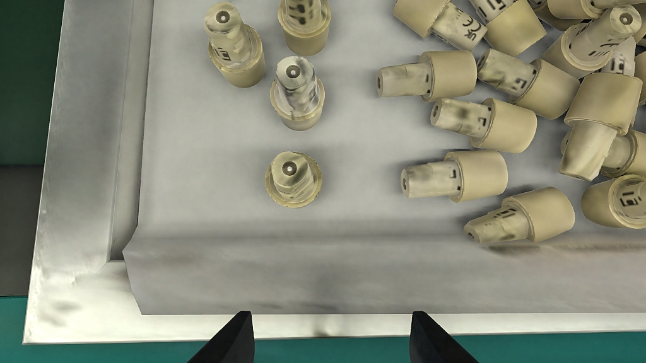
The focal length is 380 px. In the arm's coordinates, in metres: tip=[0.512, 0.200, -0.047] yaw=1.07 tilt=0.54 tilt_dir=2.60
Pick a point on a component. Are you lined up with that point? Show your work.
Component: pixel (461, 176)
Spot straight below the gripper: (329, 307)
Error right in the image ≈ 0.053 m
Error up in the image ≈ 0.047 m
Image right, in the arm's axes = (cos(yaw), sin(yaw)) = (cos(1.07), sin(1.07)) = (0.480, 0.877)
Image up, in the arm's axes = (-sin(yaw), cos(yaw)) = (-0.877, 0.480)
Move = error right × image right + error up × image up = 0.053 × (0.480, 0.877) + 0.047 × (-0.877, 0.480) = (-0.016, 0.069) m
New position = tip + move = (0.512, 0.200) + (-0.016, 0.069) = (0.496, 0.269) m
Length of the move = √((-0.016)² + 0.069²) = 0.071 m
Lined up (within 0.02 m)? 0.071 ≥ 0.02, so no
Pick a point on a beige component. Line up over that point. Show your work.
Beige component: pixel (613, 96)
Spot straight below the gripper: (329, 307)
Error right in the image ≈ 0.104 m
Error up in the image ≈ 0.075 m
Image right, in the arm's axes = (cos(yaw), sin(yaw)) = (cos(1.07), sin(1.07)) = (0.480, 0.877)
Image up, in the arm's axes = (-sin(yaw), cos(yaw)) = (-0.877, 0.480)
Move = error right × image right + error up × image up = 0.104 × (0.480, 0.877) + 0.075 × (-0.877, 0.480) = (-0.016, 0.127) m
New position = tip + move = (0.512, 0.200) + (-0.016, 0.127) = (0.496, 0.327) m
Length of the move = √((-0.016)² + 0.127²) = 0.128 m
Lined up before moving (within 0.02 m)? 0.128 ≥ 0.02, so no
